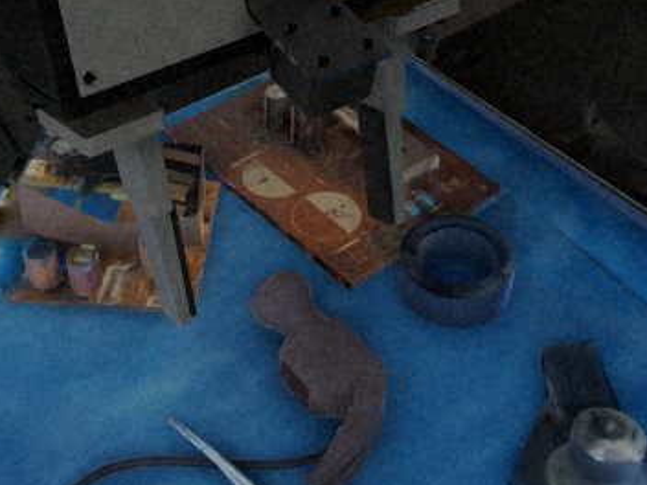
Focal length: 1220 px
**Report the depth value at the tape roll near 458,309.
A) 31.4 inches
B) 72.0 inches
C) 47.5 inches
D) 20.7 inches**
D

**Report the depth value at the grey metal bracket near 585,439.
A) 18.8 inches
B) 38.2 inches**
A

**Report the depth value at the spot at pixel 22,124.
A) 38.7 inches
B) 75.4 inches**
A

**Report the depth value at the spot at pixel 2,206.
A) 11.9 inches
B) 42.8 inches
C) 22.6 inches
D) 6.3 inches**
C

